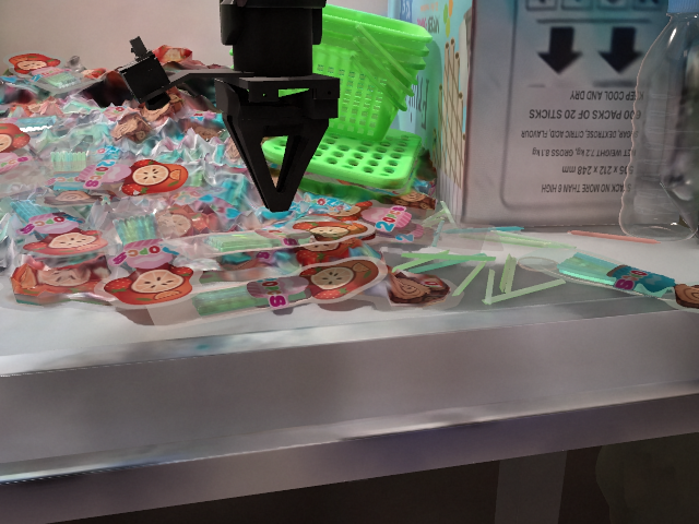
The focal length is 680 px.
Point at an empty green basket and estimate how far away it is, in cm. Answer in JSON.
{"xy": [366, 26], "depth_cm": 68.1}
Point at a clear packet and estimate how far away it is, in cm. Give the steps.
Pixel: (404, 221)
Edge pixels: (333, 211), (484, 239)
Apparent span = √((484 - 333)² + (239 - 211)²) = 154 px
Actual span ≈ 13.6 cm
Distance from the camera = focal length · actual span / apparent span = 680 · 13.6 / 154 = 60.1 cm
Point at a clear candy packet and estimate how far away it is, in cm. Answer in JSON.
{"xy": [194, 248], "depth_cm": 49.0}
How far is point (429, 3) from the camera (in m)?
0.753
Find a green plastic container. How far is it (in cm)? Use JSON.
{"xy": [344, 166], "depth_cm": 64.9}
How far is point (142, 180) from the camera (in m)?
0.600
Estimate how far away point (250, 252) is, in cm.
52.7
